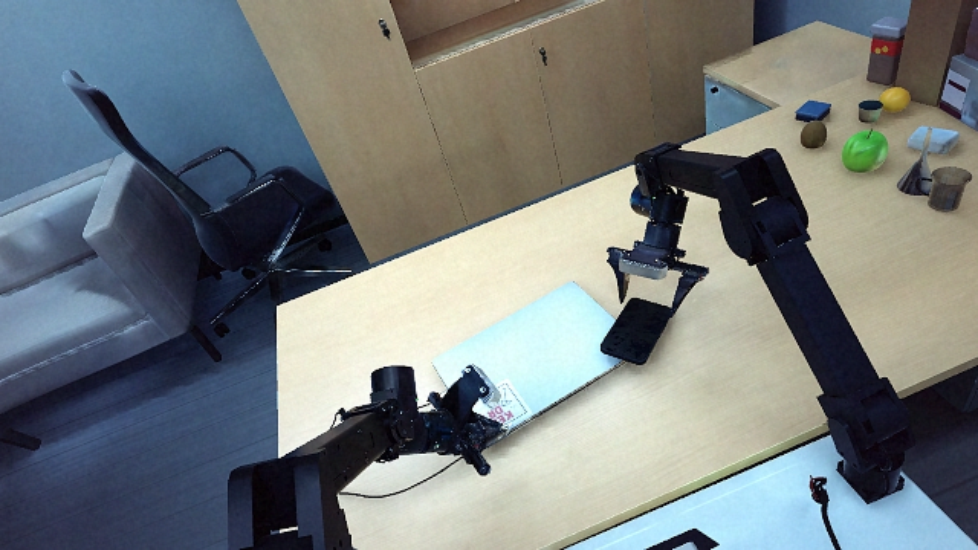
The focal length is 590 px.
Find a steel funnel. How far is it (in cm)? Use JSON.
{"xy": [916, 170], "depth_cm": 113.6}
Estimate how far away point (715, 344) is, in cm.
100.8
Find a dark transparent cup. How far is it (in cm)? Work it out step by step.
Position in the image: (949, 182)
Endpoints: (931, 207), (950, 166)
Apparent size = √((950 − 931)² + (207 − 166)²) = 45 px
Physical size ≈ 7.9 cm
Depth = focal length × physical size ÷ apparent size = 590 × 7.9 ÷ 45 = 103.6 cm
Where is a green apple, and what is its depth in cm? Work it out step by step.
Position in the image: (867, 159)
Endpoints: (850, 137), (879, 166)
Apparent size = √((879 − 850)² + (166 − 137)²) = 41 px
Physical size ≈ 8.1 cm
Depth = focal length × physical size ÷ apparent size = 590 × 8.1 ÷ 41 = 116.6 cm
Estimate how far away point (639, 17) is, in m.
2.43
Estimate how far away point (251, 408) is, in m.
2.25
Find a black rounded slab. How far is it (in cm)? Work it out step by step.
Position in the image: (622, 344)
Endpoints: (616, 319), (656, 341)
Apparent size = √((656 − 616)² + (341 − 319)²) = 46 px
Physical size ≈ 8.2 cm
Depth = focal length × physical size ÷ apparent size = 590 × 8.2 ÷ 46 = 105.2 cm
